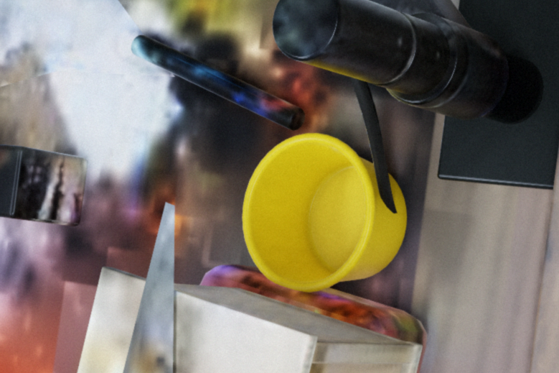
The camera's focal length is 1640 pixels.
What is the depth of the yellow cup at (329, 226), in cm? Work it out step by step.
Actual size ≈ 8.9 cm
Endpoints: (253, 173), (386, 266)
Size in pixels = √((386 - 253)² + (266 - 173)²) = 162 px
Distance = focal length × actual size / size in pixels = 1640 × 8.9 / 162 = 90.1 cm
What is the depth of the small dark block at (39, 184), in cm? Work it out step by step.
Actual size ≈ 4.4 cm
Endpoints: (35, 221), (44, 150)
Size in pixels = √((44 - 35)² + (221 - 150)²) = 72 px
Distance = focal length × actual size / size in pixels = 1640 × 4.4 / 72 = 100.2 cm
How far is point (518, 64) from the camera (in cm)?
83.9
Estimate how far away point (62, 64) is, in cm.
106.1
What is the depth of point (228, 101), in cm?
98.3
